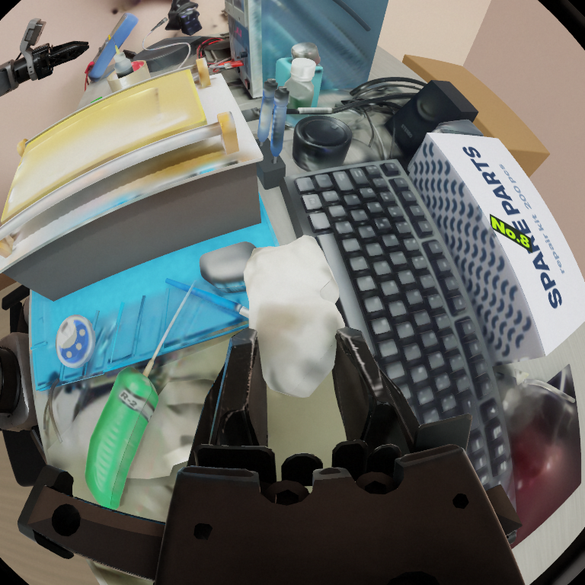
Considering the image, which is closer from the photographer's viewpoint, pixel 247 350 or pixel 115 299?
pixel 247 350

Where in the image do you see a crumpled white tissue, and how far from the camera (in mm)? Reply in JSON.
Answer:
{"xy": [272, 279], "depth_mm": 96}

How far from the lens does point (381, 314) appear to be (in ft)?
0.744

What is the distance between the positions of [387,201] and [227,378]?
0.829ft

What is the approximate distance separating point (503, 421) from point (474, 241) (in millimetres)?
173

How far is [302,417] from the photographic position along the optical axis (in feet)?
0.687

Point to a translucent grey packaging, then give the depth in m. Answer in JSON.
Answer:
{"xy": [449, 127], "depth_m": 0.234}

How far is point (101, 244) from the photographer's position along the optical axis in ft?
0.648

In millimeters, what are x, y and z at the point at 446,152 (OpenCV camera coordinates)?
(153, -138, 221)

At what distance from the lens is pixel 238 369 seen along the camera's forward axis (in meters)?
0.065

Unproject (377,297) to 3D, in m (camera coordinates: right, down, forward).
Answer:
(0.072, 0.004, 0.229)

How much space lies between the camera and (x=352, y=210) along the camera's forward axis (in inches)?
10.12

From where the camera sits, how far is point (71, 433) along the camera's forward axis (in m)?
0.186

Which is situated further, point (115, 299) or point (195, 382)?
point (115, 299)

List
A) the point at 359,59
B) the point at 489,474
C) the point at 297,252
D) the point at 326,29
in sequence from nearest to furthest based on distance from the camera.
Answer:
the point at 297,252
the point at 489,474
the point at 326,29
the point at 359,59

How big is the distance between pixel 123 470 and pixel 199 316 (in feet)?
0.496

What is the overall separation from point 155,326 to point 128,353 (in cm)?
3.7

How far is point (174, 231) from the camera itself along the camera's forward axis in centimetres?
22.8

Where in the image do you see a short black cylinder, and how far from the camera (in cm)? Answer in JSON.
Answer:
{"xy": [330, 140], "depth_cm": 26.5}

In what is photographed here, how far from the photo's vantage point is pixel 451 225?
242 mm
